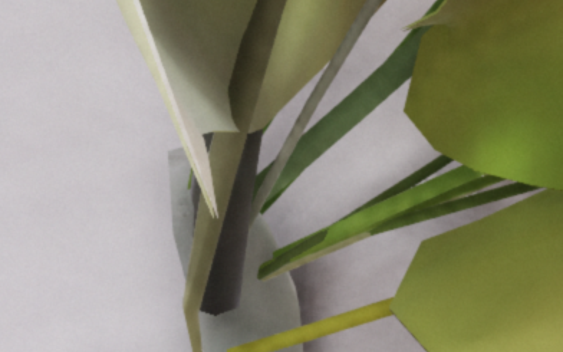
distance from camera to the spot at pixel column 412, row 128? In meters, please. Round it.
Around 0.15 meters.
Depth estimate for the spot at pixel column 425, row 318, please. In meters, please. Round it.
Roughly 0.08 meters from the viewpoint.
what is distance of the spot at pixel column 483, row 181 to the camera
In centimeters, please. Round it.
Depth: 12 centimeters.
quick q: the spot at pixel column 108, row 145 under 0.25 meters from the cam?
Yes.
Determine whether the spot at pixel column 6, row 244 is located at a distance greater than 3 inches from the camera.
Yes.
